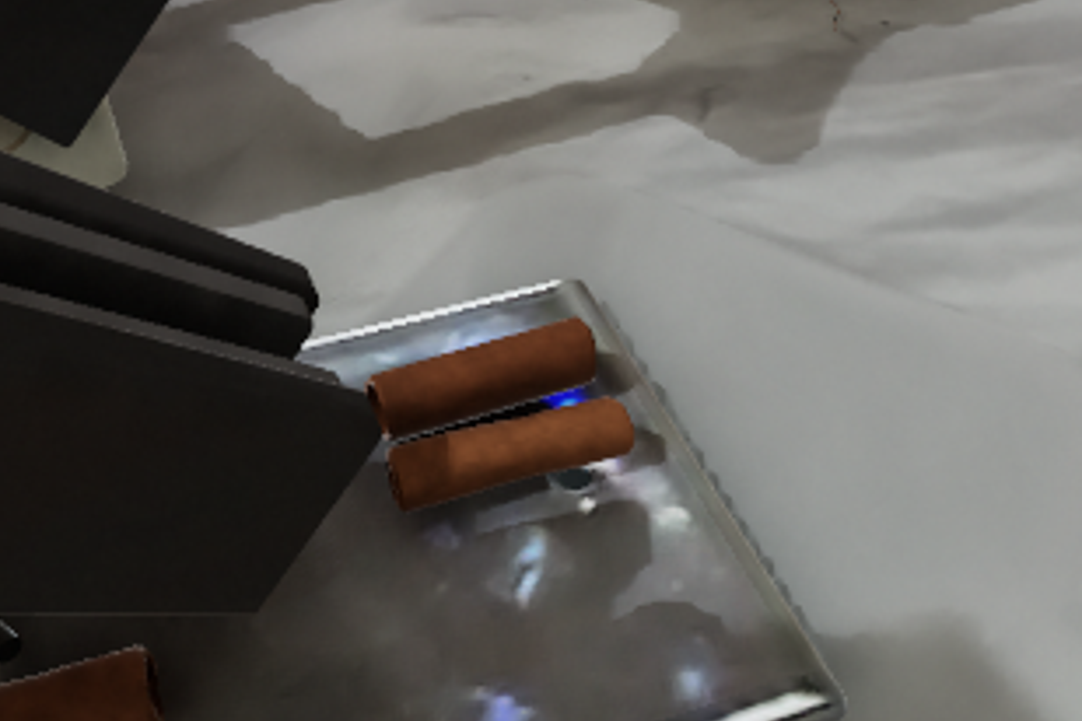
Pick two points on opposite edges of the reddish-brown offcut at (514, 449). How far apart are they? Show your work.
Actual span ~ 2.8 cm
Endpoints: (388, 482), (629, 420)
Apparent span = sqrt((629 - 388)**2 + (482 - 420)**2) = 249 px
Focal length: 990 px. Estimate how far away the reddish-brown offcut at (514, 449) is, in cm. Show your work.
Depth = focal length * actual span / apparent span = 990 * 2.8 / 249 = 11.1 cm
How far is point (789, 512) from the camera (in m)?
0.117
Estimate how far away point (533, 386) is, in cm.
11.8
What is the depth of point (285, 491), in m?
0.070
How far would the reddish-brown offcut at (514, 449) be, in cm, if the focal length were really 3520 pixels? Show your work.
Depth = focal length * actual span / apparent span = 3520 * 2.8 / 249 = 39.6 cm
